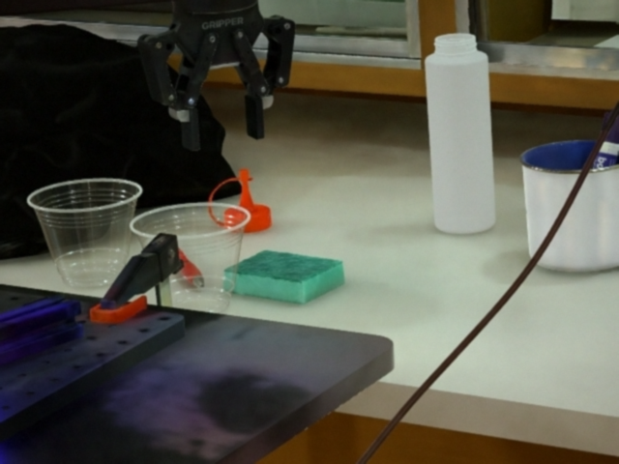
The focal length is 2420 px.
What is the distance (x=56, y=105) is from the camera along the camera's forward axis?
2.259m

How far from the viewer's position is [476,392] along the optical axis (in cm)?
170.5

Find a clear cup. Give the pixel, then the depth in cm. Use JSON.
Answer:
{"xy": [100, 207], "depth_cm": 196.6}

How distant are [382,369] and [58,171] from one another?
673 mm

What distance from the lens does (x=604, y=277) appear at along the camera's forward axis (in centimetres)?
193.7

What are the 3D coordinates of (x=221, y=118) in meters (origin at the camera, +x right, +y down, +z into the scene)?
(-0.093, -0.120, 2.549)

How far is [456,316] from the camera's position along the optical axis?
6.134 ft

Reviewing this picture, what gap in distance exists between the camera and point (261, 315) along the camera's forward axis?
1905 millimetres

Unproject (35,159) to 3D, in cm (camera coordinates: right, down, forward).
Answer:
(-24.9, -6.6, 219.7)

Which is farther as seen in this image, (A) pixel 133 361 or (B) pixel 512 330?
(B) pixel 512 330

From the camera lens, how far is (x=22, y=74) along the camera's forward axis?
226.4 centimetres

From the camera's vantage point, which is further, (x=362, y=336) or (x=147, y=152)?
(x=147, y=152)

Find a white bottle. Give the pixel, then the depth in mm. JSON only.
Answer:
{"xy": [452, 111], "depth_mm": 2044}

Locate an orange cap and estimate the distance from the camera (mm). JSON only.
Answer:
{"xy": [261, 219], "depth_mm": 2129}

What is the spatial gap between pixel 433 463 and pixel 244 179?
27.54 inches

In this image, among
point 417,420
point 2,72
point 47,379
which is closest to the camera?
point 47,379

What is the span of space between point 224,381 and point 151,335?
80mm

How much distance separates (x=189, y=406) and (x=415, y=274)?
1.658 feet

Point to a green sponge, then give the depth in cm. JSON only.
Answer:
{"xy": [301, 279], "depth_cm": 192.0}

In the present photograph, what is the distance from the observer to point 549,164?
2.008 m

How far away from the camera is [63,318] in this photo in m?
1.594
